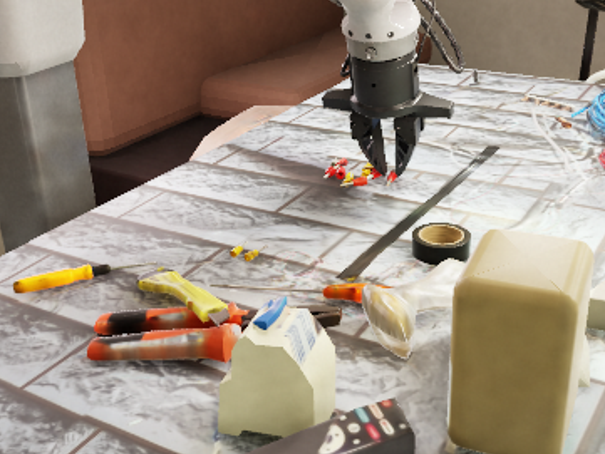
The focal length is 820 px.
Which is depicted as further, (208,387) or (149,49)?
(149,49)

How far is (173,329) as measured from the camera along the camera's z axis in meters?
0.681

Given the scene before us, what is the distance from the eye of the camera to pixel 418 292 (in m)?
0.697

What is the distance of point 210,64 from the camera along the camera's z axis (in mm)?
2769

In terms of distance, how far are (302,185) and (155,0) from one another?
5.584 ft

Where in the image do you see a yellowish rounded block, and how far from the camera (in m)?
(496, 362), 0.502 m

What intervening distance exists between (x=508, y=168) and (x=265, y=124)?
1.206 feet

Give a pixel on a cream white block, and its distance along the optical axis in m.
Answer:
[284, 357], 0.536 m

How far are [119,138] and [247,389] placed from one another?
204.2 centimetres

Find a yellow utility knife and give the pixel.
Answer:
(185, 294)

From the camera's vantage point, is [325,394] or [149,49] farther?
[149,49]

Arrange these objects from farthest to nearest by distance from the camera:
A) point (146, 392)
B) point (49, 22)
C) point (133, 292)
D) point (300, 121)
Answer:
1. point (300, 121)
2. point (49, 22)
3. point (133, 292)
4. point (146, 392)

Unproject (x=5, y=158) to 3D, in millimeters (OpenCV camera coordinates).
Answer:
(-380, -88, 1044)

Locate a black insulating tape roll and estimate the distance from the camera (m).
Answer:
[424,243], 0.781 m

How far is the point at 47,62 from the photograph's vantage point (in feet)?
3.274

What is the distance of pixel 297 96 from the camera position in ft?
8.449

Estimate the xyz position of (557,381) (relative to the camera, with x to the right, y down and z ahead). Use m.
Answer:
(0.152, 0.092, 0.491)

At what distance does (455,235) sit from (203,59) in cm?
206.2

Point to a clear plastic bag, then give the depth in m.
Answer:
(431, 294), 0.697 m

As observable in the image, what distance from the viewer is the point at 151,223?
89.6cm

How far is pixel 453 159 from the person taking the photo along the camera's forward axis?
1.033 meters

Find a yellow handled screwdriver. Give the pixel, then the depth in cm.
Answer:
[49, 278], 76.4 cm

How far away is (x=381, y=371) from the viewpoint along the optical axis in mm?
633
